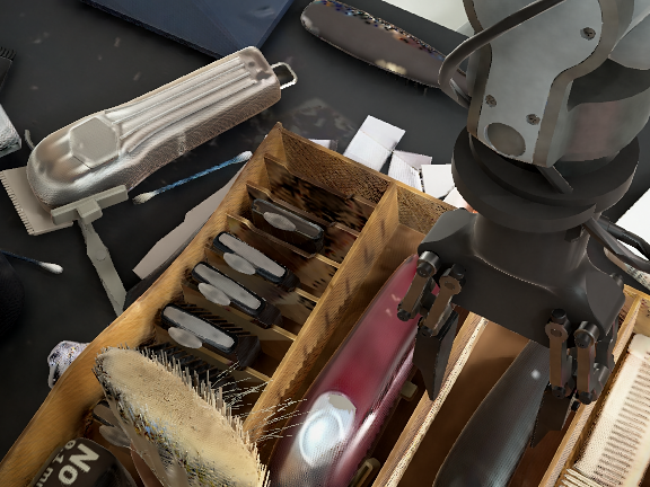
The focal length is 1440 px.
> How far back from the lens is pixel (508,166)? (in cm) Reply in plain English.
From where the picture was taken, pixel (508,166) is about 56.7 centimetres away.
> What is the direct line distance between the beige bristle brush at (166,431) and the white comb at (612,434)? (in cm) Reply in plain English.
The 3D distance between the beige bristle brush at (166,431) and the white comb at (612,434) comes to 29.6 centimetres.
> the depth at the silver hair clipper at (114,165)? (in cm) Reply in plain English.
The silver hair clipper at (114,165) sits 87.7 centimetres from the camera.
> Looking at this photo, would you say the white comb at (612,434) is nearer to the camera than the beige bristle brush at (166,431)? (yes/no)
No
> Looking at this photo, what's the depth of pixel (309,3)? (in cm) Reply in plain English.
From the look of it, pixel (309,3) is 97.3 centimetres from the camera.
